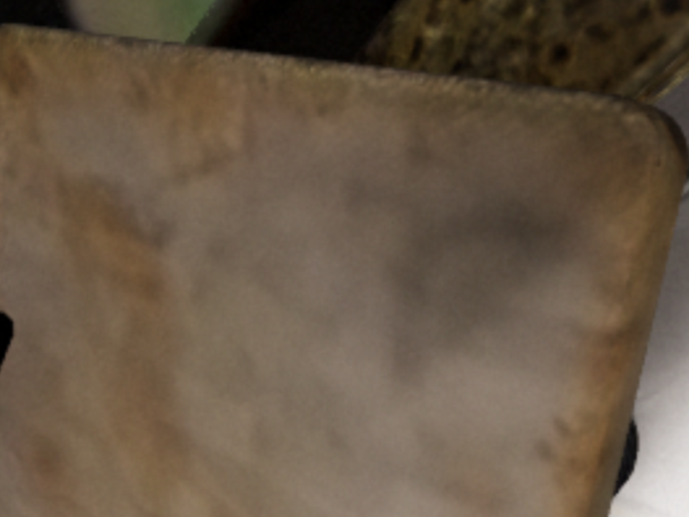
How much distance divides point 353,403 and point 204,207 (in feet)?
0.347

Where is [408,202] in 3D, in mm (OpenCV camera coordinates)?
(23, -18, 220)

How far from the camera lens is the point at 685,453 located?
344 mm

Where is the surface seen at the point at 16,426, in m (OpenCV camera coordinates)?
(-0.184, 0.098, 0.425)

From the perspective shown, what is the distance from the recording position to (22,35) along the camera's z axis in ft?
1.236

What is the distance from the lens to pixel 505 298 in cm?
19.9

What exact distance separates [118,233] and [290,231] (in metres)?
0.114

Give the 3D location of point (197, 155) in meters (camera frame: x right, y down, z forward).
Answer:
(-0.058, -0.042, 0.292)

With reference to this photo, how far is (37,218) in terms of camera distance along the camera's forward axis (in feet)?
1.262

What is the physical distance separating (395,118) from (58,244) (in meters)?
0.224

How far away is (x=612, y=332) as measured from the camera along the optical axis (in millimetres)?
177

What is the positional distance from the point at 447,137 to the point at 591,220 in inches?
2.13

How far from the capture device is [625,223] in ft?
0.563

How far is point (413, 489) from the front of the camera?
9.04 inches

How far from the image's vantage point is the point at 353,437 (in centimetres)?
24.6

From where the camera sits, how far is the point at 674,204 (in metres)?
0.184
